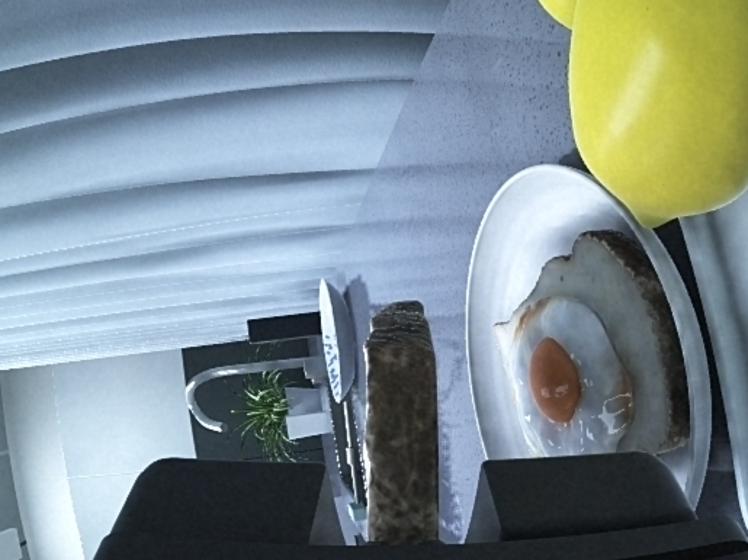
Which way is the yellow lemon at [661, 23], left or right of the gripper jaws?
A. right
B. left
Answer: A
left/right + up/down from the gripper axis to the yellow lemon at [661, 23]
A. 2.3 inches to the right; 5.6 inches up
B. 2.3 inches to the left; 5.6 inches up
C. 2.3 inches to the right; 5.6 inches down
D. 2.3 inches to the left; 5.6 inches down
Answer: A
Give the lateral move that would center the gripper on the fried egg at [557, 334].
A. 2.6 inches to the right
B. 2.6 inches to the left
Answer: A
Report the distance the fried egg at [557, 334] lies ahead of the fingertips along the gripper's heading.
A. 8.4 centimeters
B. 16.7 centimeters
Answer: A
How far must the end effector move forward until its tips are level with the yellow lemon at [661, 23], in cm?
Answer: 0.6 centimeters.
